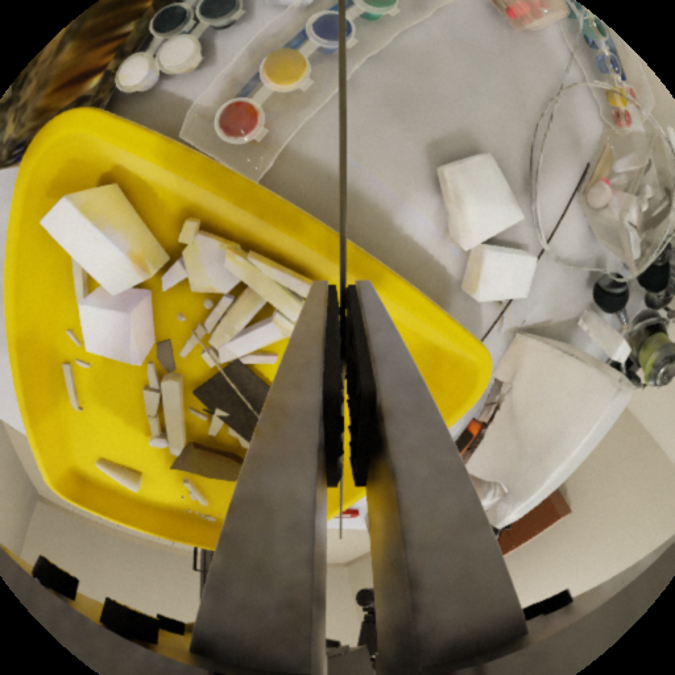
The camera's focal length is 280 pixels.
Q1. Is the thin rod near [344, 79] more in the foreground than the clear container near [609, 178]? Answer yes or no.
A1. Yes.

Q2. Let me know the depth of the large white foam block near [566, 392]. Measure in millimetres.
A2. 176 mm, roughly.

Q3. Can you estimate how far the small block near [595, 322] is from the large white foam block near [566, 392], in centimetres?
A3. They're about 7.7 cm apart.

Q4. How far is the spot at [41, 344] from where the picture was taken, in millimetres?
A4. About 106 mm.

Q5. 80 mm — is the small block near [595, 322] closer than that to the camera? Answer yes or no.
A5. No.

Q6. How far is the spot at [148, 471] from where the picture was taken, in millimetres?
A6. Estimated at 206 mm.

